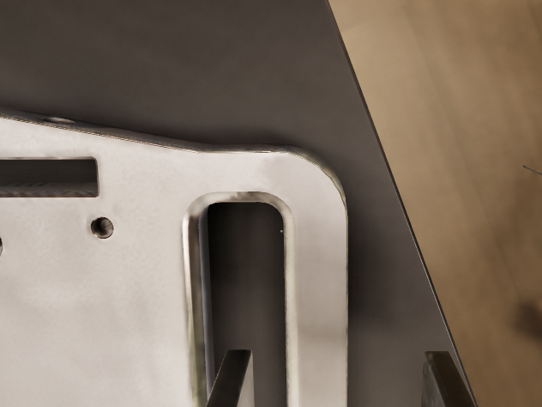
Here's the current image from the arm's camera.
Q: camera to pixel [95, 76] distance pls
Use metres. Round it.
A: 0.19m
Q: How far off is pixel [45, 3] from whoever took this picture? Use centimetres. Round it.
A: 18cm
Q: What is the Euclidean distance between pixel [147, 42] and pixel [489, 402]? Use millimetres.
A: 1030mm
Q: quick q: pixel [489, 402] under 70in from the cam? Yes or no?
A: yes
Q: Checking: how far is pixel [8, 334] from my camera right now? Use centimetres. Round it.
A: 19cm
